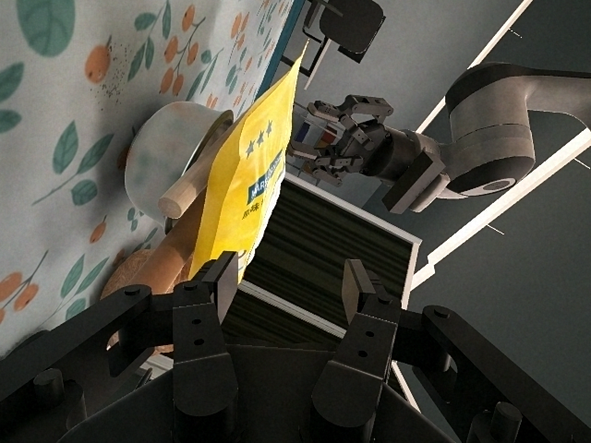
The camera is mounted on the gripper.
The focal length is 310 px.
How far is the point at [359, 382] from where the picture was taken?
6.4 centimetres
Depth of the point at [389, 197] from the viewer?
44.0 centimetres
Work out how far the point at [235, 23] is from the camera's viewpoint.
37.0 centimetres
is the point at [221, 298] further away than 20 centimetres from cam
no
